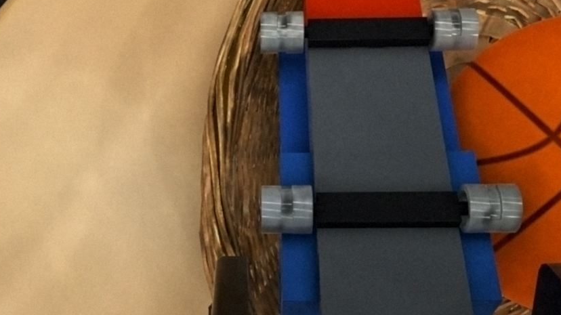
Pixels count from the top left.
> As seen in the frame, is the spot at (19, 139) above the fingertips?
yes
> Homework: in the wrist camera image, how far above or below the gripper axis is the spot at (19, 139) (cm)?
1.3 cm up
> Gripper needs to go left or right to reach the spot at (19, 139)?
left
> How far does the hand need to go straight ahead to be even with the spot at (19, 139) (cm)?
7.9 cm
